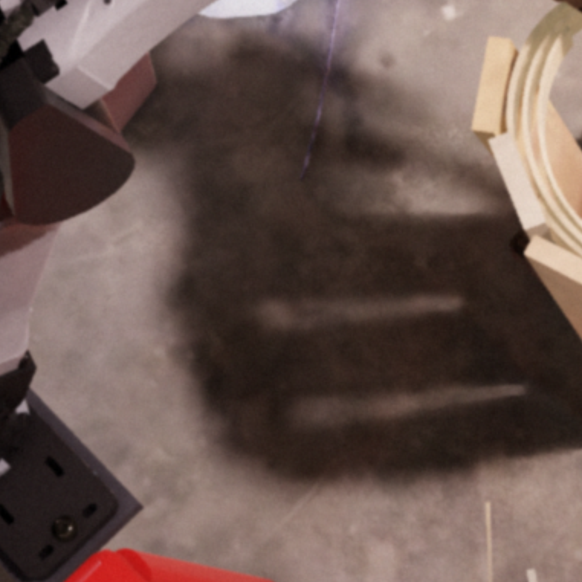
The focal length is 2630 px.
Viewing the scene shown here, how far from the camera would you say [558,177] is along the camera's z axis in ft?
4.90

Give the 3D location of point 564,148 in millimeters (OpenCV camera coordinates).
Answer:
(156, -81, 1500)

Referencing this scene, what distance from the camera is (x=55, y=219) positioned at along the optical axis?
1277 mm

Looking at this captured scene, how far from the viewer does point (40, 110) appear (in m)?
1.17

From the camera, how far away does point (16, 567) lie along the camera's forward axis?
5.150 feet

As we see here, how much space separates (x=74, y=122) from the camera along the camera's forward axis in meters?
1.20

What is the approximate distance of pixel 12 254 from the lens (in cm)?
134.5

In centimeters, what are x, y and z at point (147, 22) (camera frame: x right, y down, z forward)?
(-6.5, -12.1, 118.5)

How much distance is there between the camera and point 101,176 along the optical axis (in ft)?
4.13

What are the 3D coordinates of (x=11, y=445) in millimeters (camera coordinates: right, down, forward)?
(-165, 91, 1573)

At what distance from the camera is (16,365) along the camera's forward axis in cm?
145.7

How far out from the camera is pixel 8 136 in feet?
3.86
